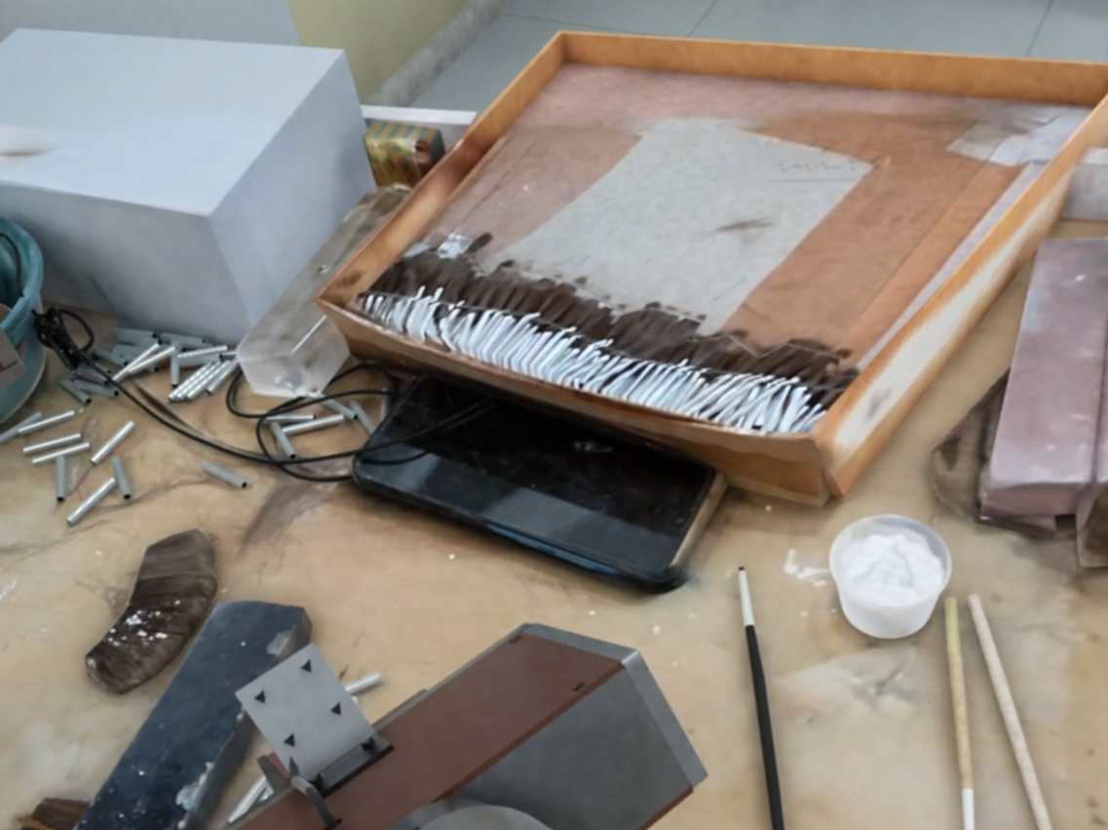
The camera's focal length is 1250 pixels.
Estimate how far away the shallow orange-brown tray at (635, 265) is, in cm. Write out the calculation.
Actual size ≈ 34.6 cm
Edges: (358, 249), (1007, 287)
Size in pixels = √((1007 − 358)² + (287 − 249)²) = 650 px
Distance from the camera = focal length × actual size ÷ size in pixels = 1250 × 34.6 ÷ 650 = 66.5 cm
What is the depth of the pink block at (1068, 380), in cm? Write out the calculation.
Actual size ≈ 4.1 cm
Edges: (1010, 371), (1101, 386)
Size in pixels = √((1101 − 1010)² + (386 − 371)²) = 92 px
Distance from the camera = focal length × actual size ÷ size in pixels = 1250 × 4.1 ÷ 92 = 55.7 cm
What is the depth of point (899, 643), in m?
0.537
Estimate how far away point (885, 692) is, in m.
0.522
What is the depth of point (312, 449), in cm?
65.3
